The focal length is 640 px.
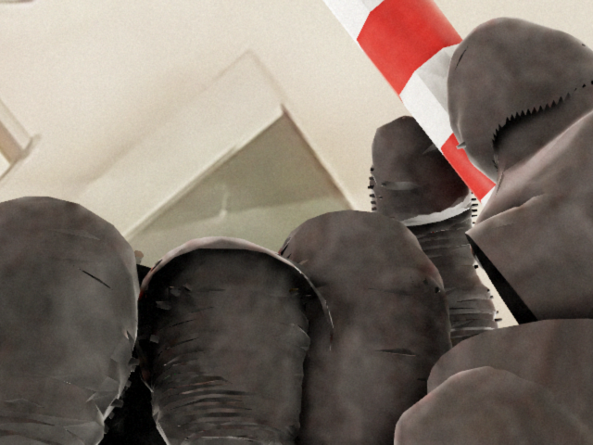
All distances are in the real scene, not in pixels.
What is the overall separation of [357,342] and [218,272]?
0.052 feet

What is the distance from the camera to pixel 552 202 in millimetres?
62

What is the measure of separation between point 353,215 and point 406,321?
1.6cm

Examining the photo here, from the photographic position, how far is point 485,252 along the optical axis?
0.061 meters

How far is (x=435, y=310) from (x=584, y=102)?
0.034 meters

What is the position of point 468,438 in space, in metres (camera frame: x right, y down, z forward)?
(0.012, 0.015, 0.043)

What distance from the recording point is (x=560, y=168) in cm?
6.7

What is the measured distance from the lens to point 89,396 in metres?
0.053

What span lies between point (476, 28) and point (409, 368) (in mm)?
56

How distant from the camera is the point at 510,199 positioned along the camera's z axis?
7.1cm

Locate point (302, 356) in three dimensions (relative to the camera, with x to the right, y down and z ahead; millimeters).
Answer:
(1, 14, 65)

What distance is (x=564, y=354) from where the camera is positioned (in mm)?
47

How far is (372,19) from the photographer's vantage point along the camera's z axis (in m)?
0.105

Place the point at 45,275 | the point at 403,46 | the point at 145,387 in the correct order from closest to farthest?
the point at 45,275, the point at 145,387, the point at 403,46

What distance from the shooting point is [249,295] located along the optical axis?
0.066m

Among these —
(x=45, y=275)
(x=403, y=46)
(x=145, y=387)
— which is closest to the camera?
(x=45, y=275)

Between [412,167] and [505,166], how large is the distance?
0.037m

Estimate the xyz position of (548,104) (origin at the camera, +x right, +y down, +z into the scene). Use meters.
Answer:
(0.033, -0.015, 0.082)

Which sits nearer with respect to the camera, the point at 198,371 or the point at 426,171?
the point at 198,371

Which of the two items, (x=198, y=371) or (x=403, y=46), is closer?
(x=198, y=371)

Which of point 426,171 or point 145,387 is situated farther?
point 426,171

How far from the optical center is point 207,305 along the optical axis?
64mm

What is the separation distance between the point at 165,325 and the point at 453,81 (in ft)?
0.184
